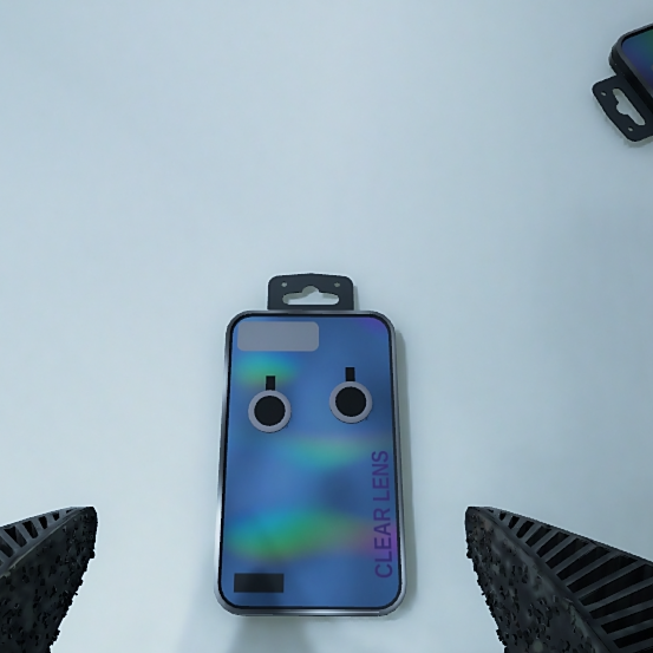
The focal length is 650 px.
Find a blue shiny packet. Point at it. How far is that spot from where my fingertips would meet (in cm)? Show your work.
Where the fingertips would meet: pixel (283, 495), depth ≈ 15.3 cm
Blue shiny packet: pixel (287, 521), depth ≈ 18.9 cm
Ahead = object depth - fingertip depth = 18.9 - 15.3 = 3.6 cm
Right of the fingertips ≈ 0.0 cm
Down from the fingertips ≈ 1.6 cm
Distance = √(ahead² + right² + down²) = √(3.6² + 0.0² + 1.6²) = 3.9 cm
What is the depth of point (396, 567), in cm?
18.4
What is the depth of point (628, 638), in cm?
8.8
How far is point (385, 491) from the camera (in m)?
0.192
